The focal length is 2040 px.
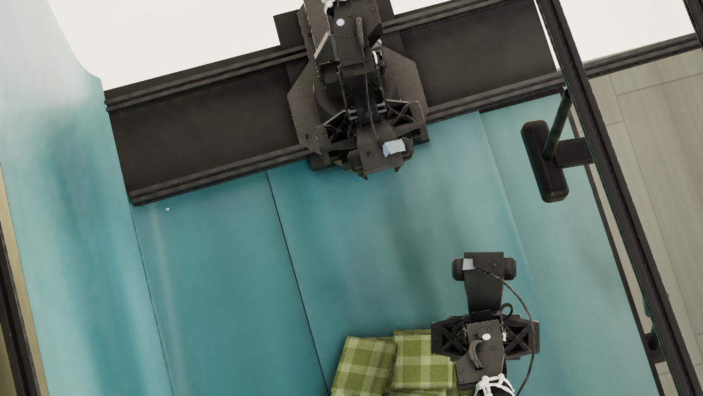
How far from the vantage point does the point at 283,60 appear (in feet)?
10.36

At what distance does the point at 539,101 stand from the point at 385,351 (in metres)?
0.47

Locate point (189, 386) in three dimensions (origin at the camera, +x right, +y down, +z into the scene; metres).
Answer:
(-0.238, 0.278, 3.001)

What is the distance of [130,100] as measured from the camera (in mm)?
3159

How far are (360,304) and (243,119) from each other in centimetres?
36.1

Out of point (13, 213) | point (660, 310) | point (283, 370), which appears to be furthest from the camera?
point (283, 370)

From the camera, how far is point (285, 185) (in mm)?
3109

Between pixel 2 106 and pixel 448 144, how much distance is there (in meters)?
1.06

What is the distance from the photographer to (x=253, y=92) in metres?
3.18

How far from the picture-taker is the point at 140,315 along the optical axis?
2.98 metres

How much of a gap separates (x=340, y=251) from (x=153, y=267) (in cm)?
28.3

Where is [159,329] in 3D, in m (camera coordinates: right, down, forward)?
(-0.285, 0.195, 3.028)

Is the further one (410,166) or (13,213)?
(410,166)

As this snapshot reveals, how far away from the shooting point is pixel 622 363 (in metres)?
2.96

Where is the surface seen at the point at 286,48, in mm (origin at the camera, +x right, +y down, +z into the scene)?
(-101, -232, 3171)

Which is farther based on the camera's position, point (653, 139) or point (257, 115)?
point (653, 139)

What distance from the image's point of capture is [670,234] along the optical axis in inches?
149.82

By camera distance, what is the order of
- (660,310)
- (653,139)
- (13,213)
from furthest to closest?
1. (653,139)
2. (13,213)
3. (660,310)

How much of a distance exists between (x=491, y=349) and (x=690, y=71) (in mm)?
1419

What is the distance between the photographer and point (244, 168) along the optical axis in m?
3.10

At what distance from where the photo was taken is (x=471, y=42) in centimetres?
317.9

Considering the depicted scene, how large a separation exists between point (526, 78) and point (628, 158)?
77.1 centimetres

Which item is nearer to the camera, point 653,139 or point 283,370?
point 283,370
